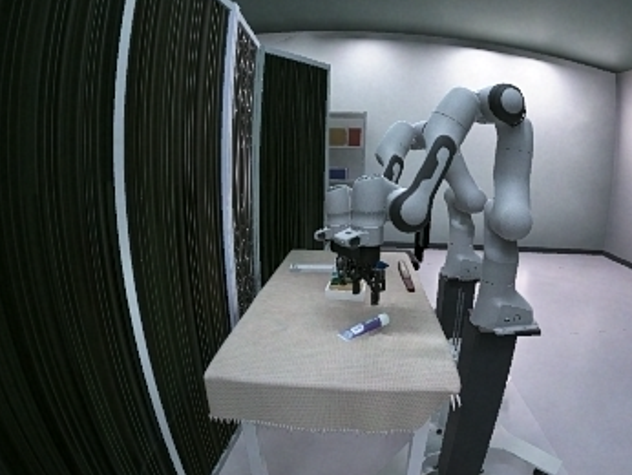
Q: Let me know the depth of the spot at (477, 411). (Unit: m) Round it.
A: 1.02 meters.
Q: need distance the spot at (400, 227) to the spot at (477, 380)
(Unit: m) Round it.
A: 0.58 meters.
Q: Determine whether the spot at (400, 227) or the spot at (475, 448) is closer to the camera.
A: The spot at (400, 227).
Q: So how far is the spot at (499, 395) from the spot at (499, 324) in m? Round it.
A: 0.27 meters.
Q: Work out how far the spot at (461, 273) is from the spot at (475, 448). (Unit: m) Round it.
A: 0.72 meters.
